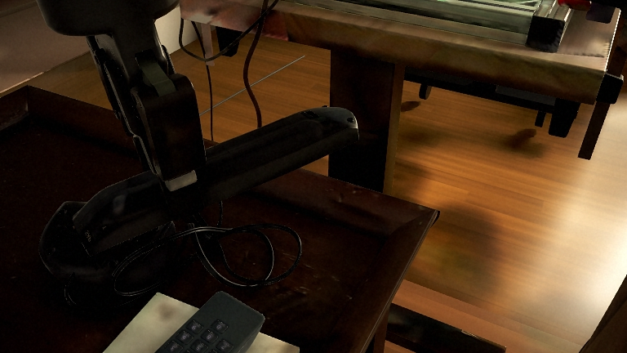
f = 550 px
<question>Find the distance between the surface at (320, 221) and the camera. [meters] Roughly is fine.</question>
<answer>0.50 m</answer>
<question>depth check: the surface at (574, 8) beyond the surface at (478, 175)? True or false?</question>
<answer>False</answer>
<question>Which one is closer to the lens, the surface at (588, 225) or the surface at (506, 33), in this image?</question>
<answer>The surface at (506, 33)</answer>
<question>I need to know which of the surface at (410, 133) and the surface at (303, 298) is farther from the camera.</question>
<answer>The surface at (410, 133)</answer>
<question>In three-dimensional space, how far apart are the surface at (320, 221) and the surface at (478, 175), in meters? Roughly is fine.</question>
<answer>1.29 m</answer>
